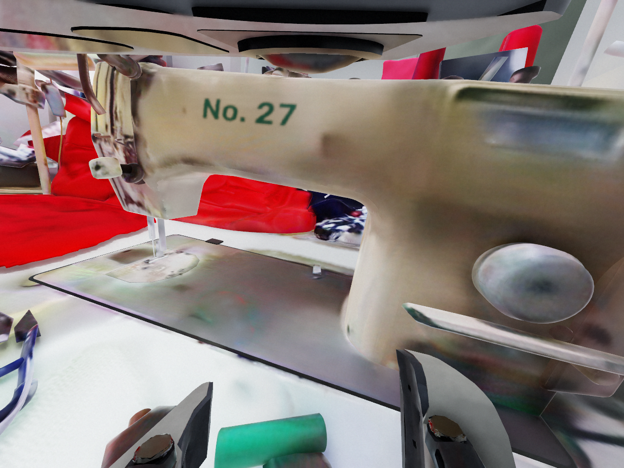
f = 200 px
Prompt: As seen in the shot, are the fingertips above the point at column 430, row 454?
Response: Yes

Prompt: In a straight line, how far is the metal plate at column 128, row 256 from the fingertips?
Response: 307 mm

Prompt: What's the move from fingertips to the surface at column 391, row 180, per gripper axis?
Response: Right 56 mm, up 119 mm, forward 12 mm

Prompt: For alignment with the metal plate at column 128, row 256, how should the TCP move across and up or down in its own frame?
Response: Left 250 mm, up 73 mm

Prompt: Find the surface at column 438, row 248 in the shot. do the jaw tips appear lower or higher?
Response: Lower

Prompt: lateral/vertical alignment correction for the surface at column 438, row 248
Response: Right 89 mm, up 75 mm

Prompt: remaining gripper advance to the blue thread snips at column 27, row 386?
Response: 12 mm

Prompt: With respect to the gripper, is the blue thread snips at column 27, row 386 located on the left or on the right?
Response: Left

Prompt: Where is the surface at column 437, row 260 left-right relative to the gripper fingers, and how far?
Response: Right 90 mm

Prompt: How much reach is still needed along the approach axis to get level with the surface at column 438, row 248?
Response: 23 mm

